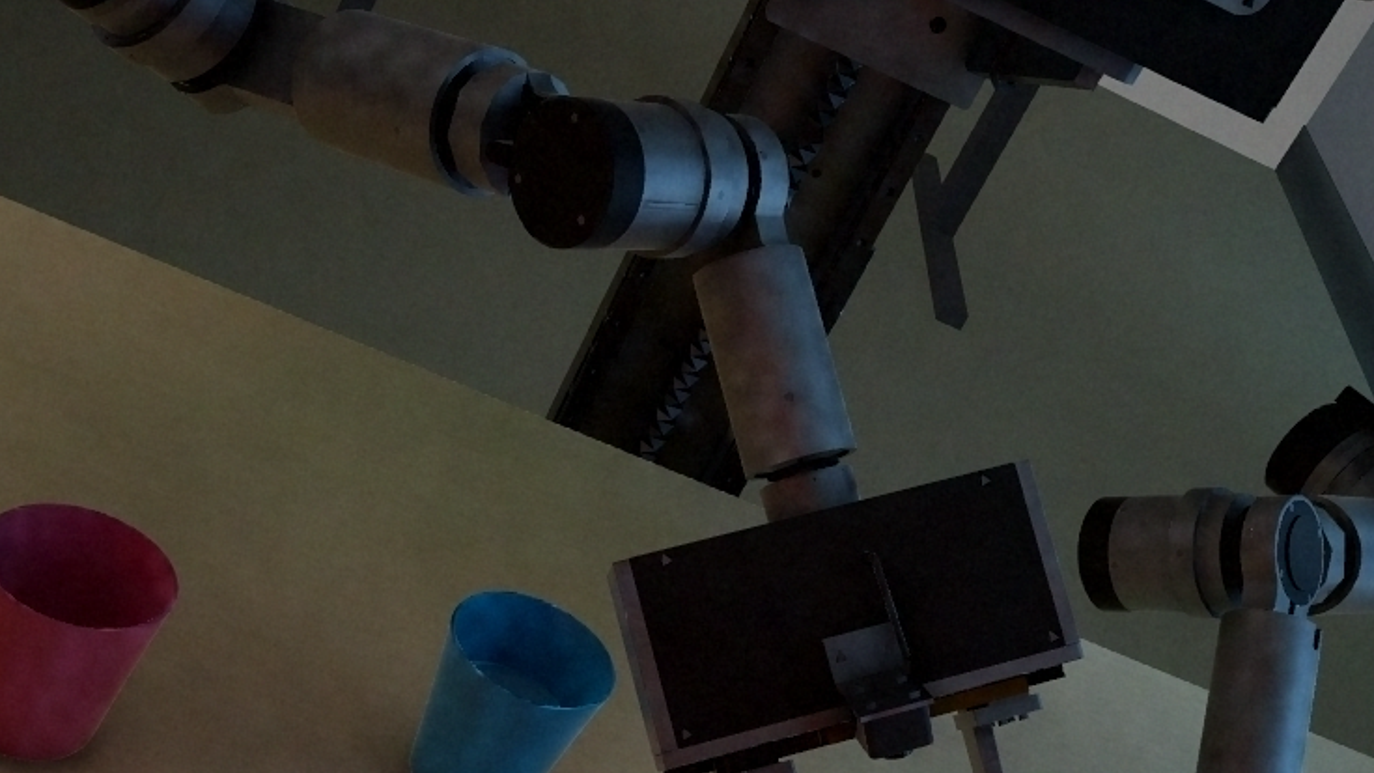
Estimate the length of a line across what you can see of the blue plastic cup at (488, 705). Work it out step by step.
True span: about 6.7 cm
Opposite edges: (431, 686), (578, 735)
Span in pixels = sqrt((578 - 431)^2 + (735 - 686)^2) = 155 px
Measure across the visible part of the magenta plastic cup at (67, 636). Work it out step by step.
True span: about 10.1 cm
Opposite edges: (49, 759), (87, 508)
Span in pixels = sqrt((87 - 49)^2 + (759 - 508)^2) = 254 px
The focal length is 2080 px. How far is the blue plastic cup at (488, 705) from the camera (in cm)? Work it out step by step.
Depth = focal length * true span / span in pixels = 2080 * 6.7 / 155 = 89.9 cm
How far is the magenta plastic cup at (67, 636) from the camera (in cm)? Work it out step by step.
Depth = focal length * true span / span in pixels = 2080 * 10.1 / 254 = 82.7 cm
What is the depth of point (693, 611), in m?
0.751
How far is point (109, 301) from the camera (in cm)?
112.6
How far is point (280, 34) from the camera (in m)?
0.904
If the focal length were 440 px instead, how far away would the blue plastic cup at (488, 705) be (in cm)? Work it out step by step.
Depth = focal length * true span / span in pixels = 440 * 6.7 / 155 = 19.0 cm
